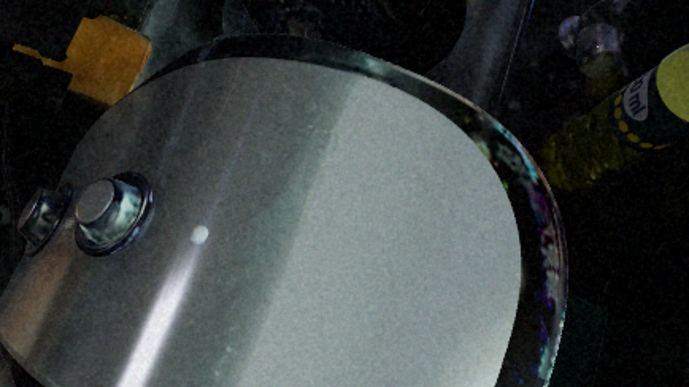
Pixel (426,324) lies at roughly 36 cm from the camera.
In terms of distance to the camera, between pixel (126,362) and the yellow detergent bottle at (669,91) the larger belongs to the yellow detergent bottle at (669,91).
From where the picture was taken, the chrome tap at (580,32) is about 80 cm away.
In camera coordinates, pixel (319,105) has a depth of 39 cm.
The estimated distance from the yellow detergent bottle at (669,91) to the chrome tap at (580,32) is 17 cm.
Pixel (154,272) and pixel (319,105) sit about 10 cm from each other.
